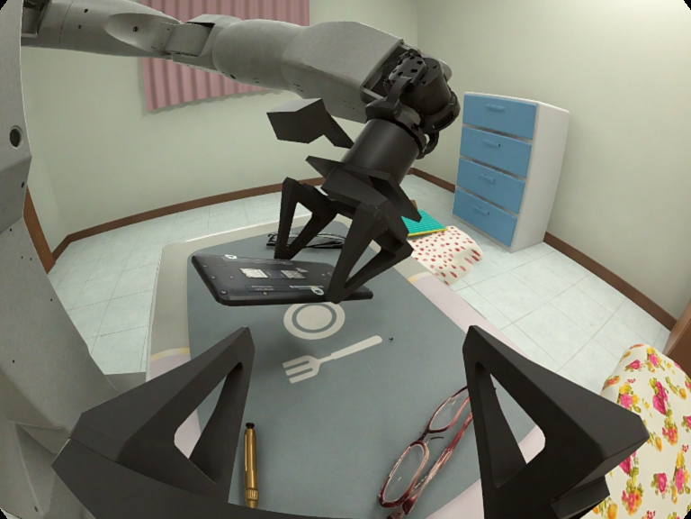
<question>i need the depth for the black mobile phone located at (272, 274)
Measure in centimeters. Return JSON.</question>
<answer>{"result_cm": 22.5}</answer>
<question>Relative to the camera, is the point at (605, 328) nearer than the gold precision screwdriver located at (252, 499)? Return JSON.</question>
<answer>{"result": false}</answer>
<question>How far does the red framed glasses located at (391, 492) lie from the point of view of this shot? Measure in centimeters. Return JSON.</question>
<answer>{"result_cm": 16.0}</answer>
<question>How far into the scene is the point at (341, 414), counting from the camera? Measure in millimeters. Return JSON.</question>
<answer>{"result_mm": 235}</answer>
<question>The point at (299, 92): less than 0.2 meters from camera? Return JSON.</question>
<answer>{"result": false}</answer>
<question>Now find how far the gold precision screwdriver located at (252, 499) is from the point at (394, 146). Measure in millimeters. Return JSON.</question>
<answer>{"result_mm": 299}</answer>
